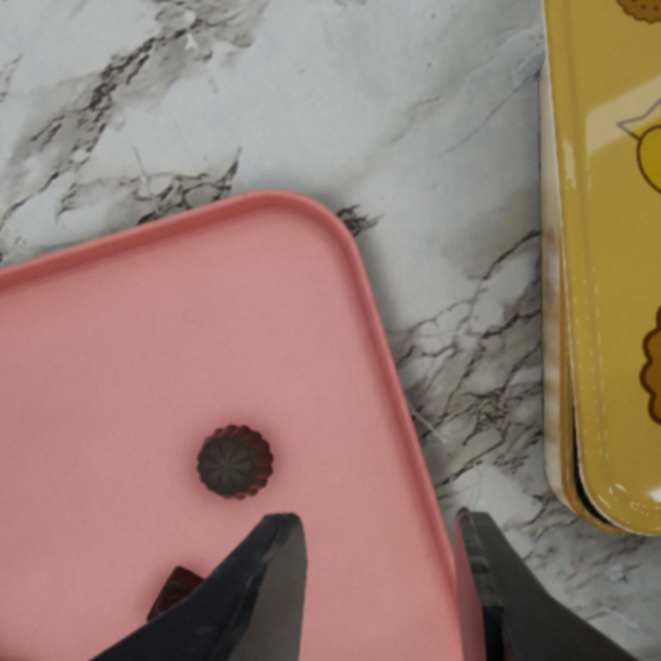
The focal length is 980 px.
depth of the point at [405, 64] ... 382 mm
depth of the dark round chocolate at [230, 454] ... 358 mm
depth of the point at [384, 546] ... 368 mm
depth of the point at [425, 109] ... 380 mm
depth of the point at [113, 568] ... 378 mm
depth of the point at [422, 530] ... 367 mm
